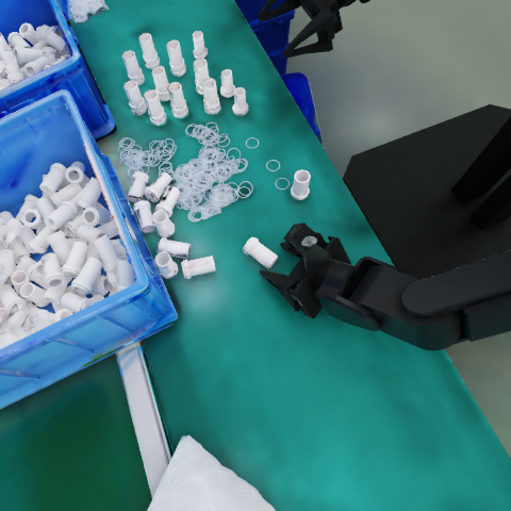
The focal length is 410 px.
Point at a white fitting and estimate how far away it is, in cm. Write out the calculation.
Pixel: (262, 258)
Edge pixels: (247, 242), (273, 264)
Size in the image = √((273 − 247)² + (264 − 242)²) = 34 px
Real size ≈ 5.6 cm
Depth = focal length × real size / size in the image = 410 × 5.6 / 34 = 67.5 cm
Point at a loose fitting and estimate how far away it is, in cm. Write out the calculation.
Pixel: (50, 264)
Edge pixels: (49, 253), (56, 288)
Size in the image = √((56 − 49)² + (288 − 253)²) = 36 px
Real size ≈ 5.5 cm
Depth = focal length × real size / size in the image = 410 × 5.5 / 36 = 62.6 cm
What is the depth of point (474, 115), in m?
1.305
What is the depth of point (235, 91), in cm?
73.0
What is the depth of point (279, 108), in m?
0.760
